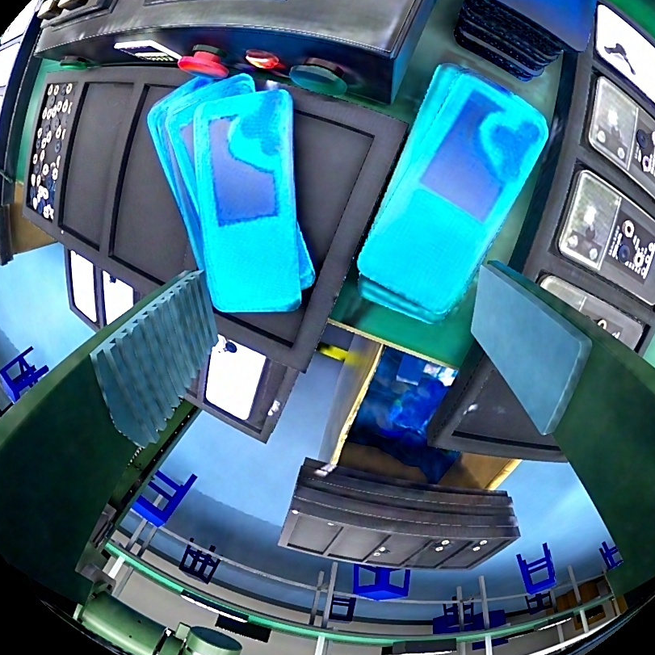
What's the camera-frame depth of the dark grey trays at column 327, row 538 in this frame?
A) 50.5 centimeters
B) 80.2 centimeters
A
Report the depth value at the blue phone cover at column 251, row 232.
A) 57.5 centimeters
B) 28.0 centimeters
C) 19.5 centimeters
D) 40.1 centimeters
C
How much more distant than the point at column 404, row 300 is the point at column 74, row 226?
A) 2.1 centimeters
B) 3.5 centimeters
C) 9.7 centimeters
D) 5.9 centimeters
B
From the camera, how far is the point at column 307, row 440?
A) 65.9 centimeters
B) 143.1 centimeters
B
